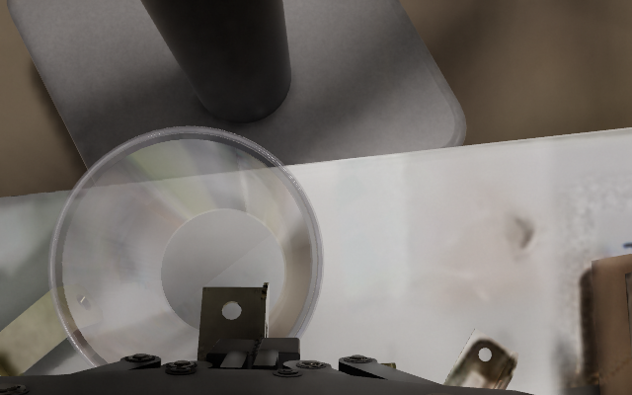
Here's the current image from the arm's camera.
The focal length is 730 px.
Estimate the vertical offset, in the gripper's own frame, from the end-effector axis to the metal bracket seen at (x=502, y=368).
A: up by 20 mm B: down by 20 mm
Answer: B
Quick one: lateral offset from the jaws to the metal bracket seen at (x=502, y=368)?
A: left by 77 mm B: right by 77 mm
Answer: B
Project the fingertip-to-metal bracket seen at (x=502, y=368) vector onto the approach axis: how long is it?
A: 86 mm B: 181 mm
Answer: A
